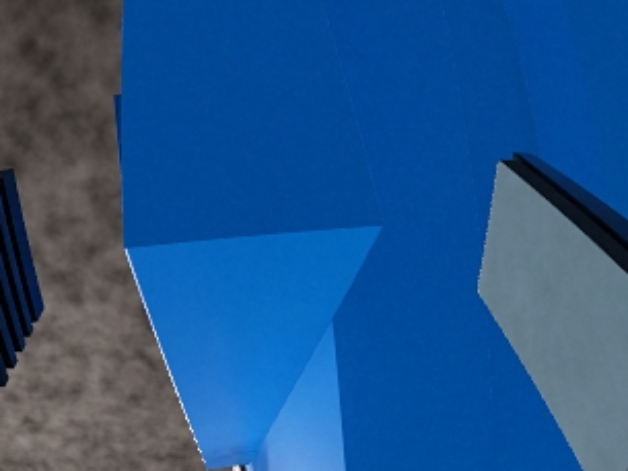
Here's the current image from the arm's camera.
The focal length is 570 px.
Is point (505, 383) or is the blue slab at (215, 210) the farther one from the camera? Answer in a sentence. From the camera's viewpoint, the farther of point (505, 383) and the blue slab at (215, 210) is point (505, 383).
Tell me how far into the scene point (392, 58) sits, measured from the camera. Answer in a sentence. Point (392, 58) lies at roughly 12.7 cm from the camera.
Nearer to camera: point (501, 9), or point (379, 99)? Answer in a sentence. From the camera's viewpoint, the closer of point (501, 9) and point (379, 99) is point (379, 99).
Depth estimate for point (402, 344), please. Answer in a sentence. The range from the camera to point (402, 344) is 12.0 cm.
